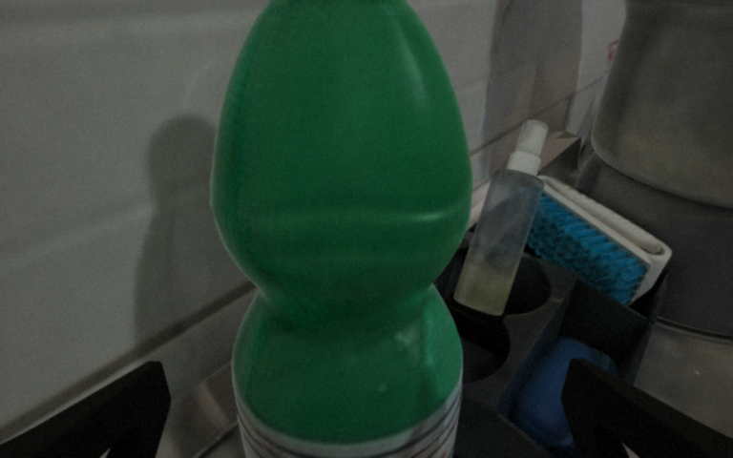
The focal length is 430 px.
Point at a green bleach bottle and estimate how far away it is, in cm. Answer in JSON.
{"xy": [357, 102], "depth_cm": 9.5}
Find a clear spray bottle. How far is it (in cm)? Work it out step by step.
Position in the image: (508, 234)
Opposite edges: (476, 309), (521, 171)
Apparent size = √((521 − 476)² + (309 − 171)²) = 145 px
Physical size ≈ 10.8 cm
Depth = focal length × physical size / apparent size = 430 × 10.8 / 145 = 32.0 cm
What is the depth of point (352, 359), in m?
0.128
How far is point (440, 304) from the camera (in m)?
0.154
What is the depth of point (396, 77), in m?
0.098
